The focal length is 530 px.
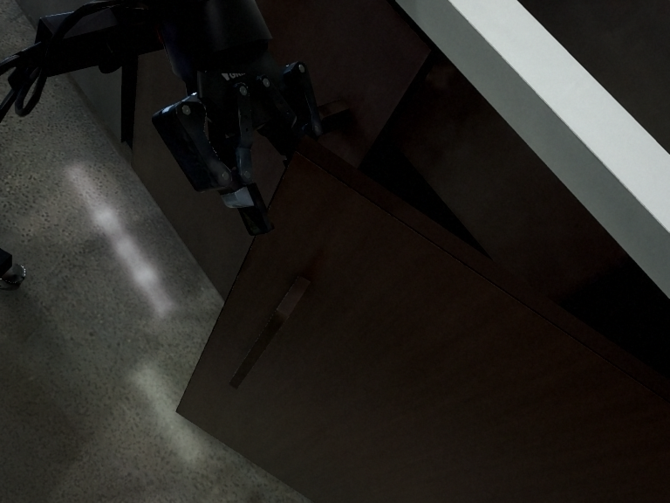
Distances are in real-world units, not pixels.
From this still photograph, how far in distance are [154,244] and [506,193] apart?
84.3 cm

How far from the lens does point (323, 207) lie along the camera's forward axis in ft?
1.320

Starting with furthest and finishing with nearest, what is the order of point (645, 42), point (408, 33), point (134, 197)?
point (134, 197) > point (645, 42) > point (408, 33)

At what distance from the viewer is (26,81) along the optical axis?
38.6 centimetres

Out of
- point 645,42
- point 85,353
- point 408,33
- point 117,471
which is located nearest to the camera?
point 408,33

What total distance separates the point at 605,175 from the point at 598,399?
0.575ft

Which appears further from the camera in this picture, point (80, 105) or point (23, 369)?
point (80, 105)

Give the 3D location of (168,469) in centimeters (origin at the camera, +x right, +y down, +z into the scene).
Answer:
(-30.6, 40.1, 97.5)

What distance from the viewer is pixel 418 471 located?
67.2 cm

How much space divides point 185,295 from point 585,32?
0.907 m

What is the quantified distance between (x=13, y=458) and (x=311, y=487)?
509mm

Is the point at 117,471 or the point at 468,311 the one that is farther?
the point at 117,471

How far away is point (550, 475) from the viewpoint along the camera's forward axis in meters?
0.531

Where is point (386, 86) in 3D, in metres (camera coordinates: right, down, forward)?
(0.054, -0.172, 0.554)

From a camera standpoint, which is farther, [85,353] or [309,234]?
[85,353]

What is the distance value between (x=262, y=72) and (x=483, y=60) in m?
0.194

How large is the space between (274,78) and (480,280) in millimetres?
213

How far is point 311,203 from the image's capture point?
0.405 m

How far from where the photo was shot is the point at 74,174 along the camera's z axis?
1201 millimetres

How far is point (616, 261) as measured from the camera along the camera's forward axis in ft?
1.735

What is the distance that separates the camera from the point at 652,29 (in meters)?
0.784

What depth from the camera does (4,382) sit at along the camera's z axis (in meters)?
0.950

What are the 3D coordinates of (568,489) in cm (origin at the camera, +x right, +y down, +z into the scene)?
(23.6, 24.0, 53.5)
